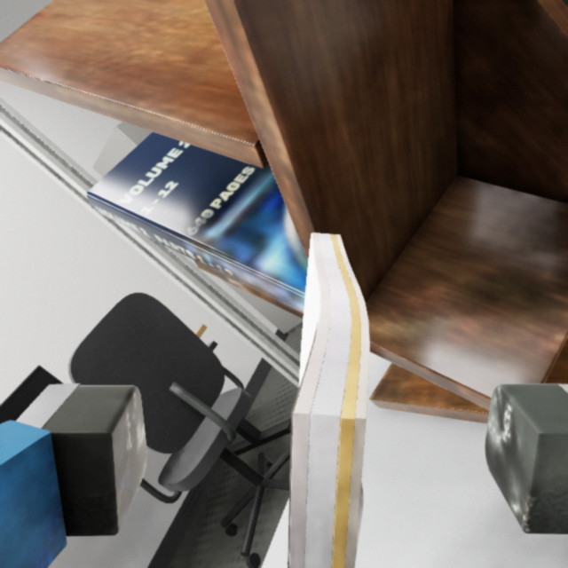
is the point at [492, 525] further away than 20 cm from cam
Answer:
yes
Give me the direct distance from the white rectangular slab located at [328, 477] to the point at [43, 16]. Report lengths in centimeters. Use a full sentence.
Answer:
The vector from the white rectangular slab located at [328, 477] to the point at [43, 16] has a length of 39.0 cm.
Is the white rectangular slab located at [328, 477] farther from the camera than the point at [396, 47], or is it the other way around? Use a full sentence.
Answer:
Of the white rectangular slab located at [328, 477] and the point at [396, 47], the one with the larger depth is the point at [396, 47].
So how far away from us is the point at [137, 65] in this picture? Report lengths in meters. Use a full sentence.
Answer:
Seen from the camera, the point at [137, 65] lies at a depth of 0.285 m.
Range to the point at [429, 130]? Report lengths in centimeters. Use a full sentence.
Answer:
Looking through the camera, the point at [429, 130] is about 30.4 cm away.
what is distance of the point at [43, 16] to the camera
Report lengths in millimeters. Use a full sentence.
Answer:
The estimated depth of the point at [43, 16] from the camera is 358 mm.
